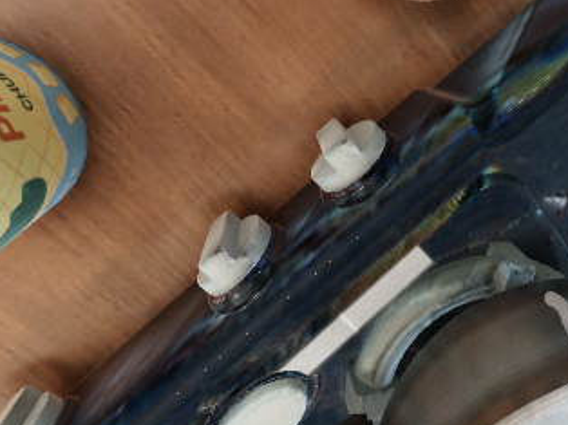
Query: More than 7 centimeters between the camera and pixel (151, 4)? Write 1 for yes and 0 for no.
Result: 1
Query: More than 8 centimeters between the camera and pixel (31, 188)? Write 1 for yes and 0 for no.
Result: 1
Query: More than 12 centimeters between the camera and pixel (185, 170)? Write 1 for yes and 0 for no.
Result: 1
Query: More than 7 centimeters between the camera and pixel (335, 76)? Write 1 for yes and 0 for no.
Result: 1
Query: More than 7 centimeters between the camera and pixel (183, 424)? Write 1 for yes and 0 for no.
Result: 1
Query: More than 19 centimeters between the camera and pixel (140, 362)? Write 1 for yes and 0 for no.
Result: 0
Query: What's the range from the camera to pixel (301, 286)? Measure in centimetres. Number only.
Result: 12.2
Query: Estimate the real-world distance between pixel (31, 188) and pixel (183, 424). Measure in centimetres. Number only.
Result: 7.8
